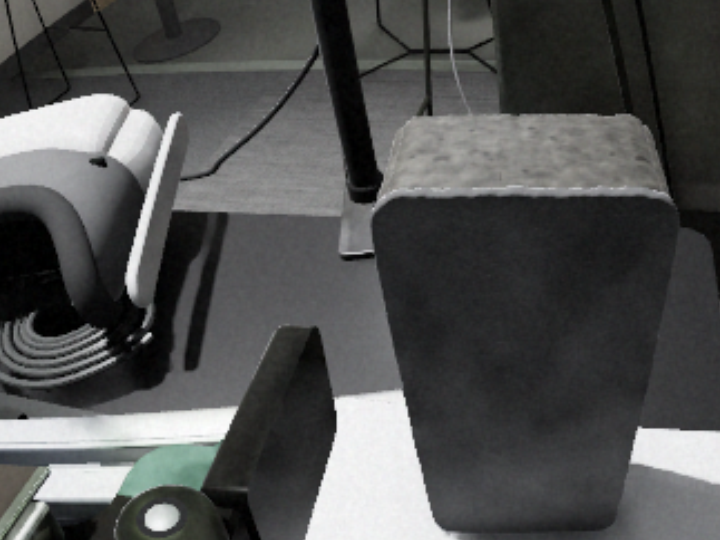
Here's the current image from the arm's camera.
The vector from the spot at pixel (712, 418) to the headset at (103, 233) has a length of 29.5 cm.
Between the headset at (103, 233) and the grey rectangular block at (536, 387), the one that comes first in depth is the grey rectangular block.
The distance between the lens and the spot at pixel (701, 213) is 140.1 cm.
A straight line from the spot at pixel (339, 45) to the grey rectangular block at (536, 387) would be 24.7 cm long.
